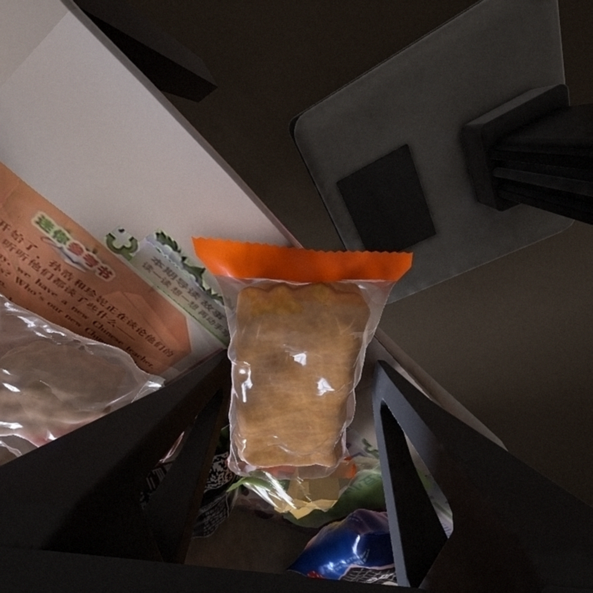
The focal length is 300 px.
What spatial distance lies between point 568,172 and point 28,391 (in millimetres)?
539

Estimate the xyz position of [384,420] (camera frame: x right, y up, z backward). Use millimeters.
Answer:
(30, -43, -101)

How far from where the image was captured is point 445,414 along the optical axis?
0.242 feet

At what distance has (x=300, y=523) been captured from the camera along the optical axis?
16.5 centimetres

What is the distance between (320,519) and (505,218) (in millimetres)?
691

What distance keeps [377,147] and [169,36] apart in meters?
0.41

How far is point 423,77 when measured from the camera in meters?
0.51

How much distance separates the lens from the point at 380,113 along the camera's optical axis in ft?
1.77

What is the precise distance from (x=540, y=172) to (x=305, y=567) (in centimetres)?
53.3

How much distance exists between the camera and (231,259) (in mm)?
82

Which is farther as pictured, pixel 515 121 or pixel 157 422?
pixel 515 121

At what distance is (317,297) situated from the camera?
0.08 meters

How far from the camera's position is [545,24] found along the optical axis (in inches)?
18.80

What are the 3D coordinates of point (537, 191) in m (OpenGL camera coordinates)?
(0.359, 0.157, -0.441)

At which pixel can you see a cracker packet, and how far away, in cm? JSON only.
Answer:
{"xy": [280, 396], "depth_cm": 9.3}

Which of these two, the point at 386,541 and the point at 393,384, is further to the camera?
the point at 386,541

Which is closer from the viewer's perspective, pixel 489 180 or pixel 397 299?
pixel 489 180

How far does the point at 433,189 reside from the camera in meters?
0.60
